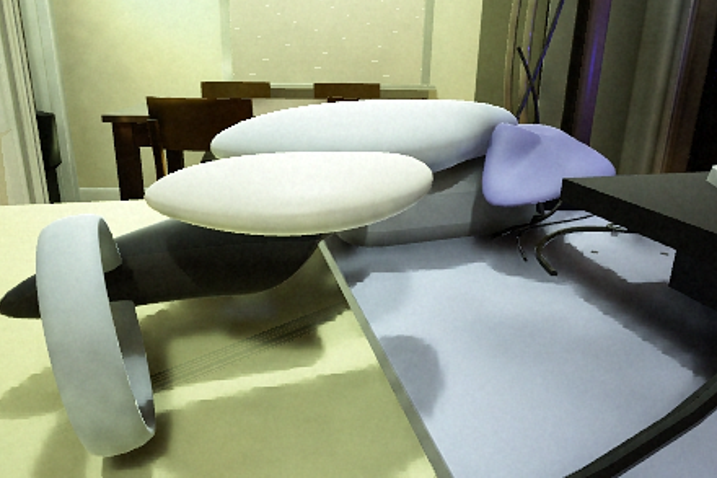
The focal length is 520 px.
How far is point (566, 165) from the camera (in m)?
0.310
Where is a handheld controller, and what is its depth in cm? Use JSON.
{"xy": [100, 403], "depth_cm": 14.5}
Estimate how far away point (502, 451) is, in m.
0.171
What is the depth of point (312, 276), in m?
0.329
